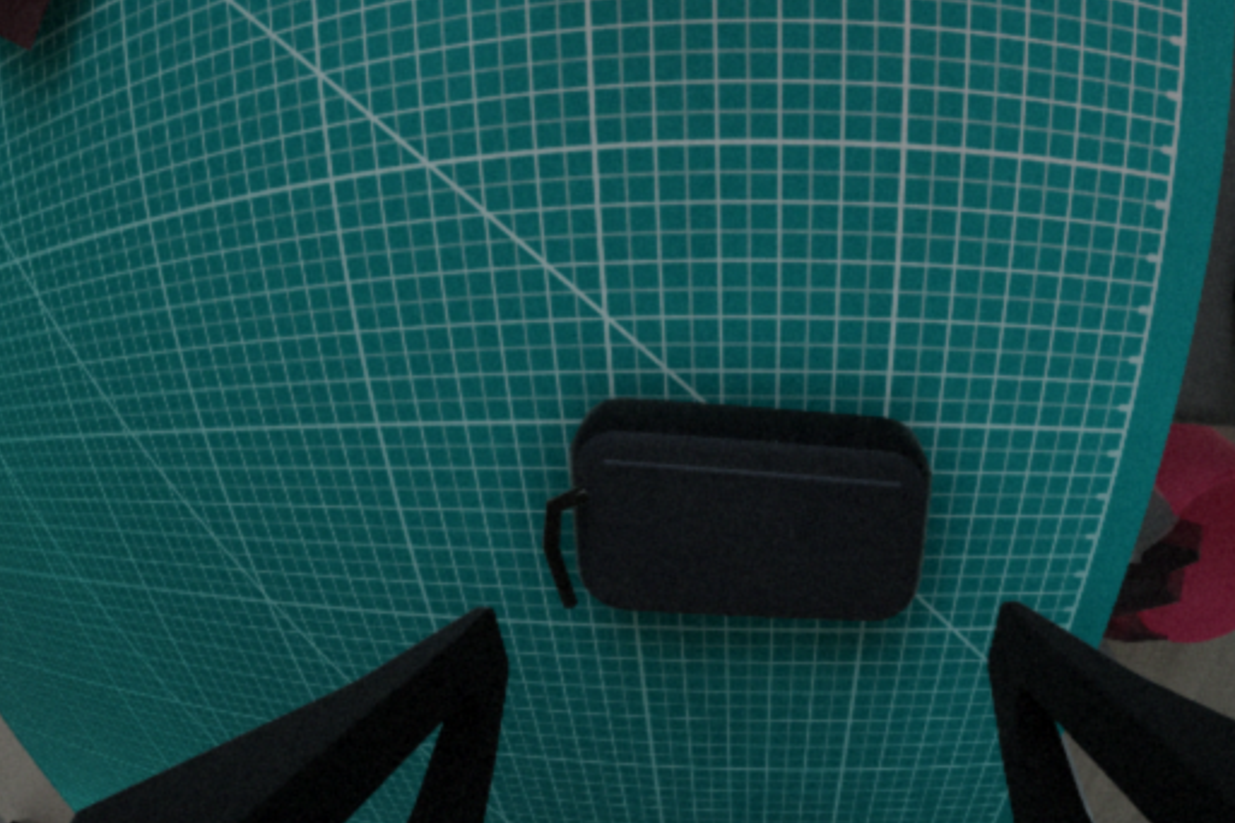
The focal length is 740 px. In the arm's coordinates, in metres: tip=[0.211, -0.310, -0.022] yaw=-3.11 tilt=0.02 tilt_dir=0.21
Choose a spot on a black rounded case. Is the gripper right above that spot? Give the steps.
Black rounded case: at (713, 518)
Spot straight below the gripper: (749, 568)
Gap right in the image ~ -0.006 m
Gap up in the image ~ 0.010 m
Image right, in the arm's axes = (cos(yaw), sin(yaw)) = (cos(-3.11), sin(-3.11)) = (-1.000, -0.032)
Image up, in the arm's axes = (-sin(yaw), cos(yaw)) = (0.032, -1.000)
Move = gap right * image right + gap up * image up = -0.006 * (-1.000, -0.032) + 0.010 * (0.032, -1.000) = (0.006, -0.010) m
Goal = tip + move = (0.211, -0.310) + (0.006, -0.010) = (0.217, -0.320) m
Length of the move = sqrt(0.006**2 + (-0.010)**2) = 0.012 m
Lined up (within 0.02 m)? 0.012 < 0.02, so yes
